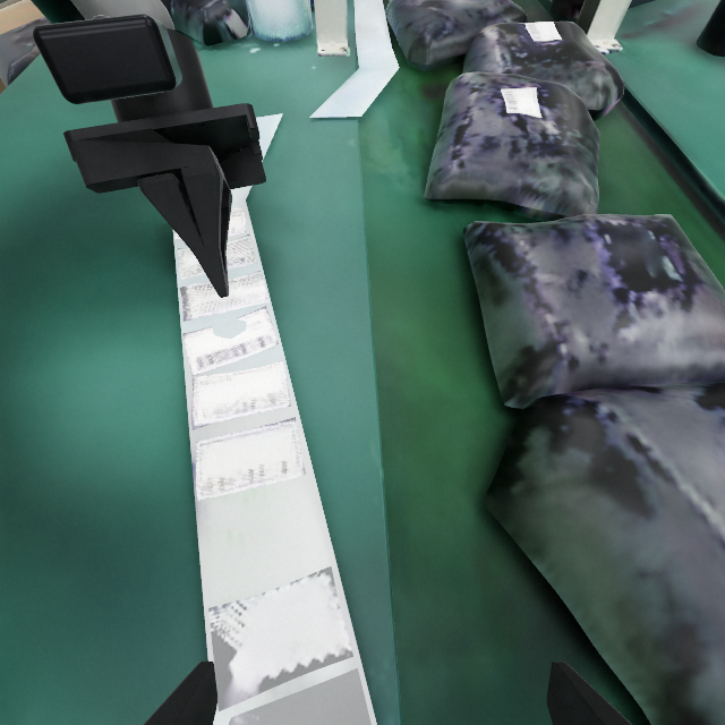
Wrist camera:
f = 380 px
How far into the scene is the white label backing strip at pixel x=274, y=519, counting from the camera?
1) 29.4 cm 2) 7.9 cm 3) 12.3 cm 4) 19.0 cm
4)
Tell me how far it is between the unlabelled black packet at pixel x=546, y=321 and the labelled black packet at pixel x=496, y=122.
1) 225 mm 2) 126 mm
1)
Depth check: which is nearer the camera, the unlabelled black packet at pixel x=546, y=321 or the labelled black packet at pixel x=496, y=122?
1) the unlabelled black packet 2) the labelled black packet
1)
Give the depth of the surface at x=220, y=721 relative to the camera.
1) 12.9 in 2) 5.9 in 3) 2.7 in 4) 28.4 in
2)
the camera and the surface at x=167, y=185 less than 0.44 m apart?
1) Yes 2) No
1)
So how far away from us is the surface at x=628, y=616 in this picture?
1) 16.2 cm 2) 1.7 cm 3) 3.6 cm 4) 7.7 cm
1)
